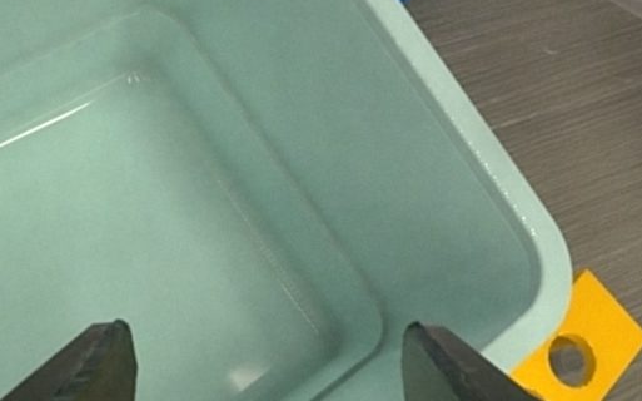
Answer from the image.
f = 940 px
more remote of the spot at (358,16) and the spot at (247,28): spot at (247,28)
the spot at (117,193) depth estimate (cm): 41.1
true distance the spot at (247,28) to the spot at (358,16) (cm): 6.5
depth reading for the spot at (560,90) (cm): 52.7
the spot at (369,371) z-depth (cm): 36.6
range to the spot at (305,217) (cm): 39.8
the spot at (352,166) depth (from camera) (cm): 36.3
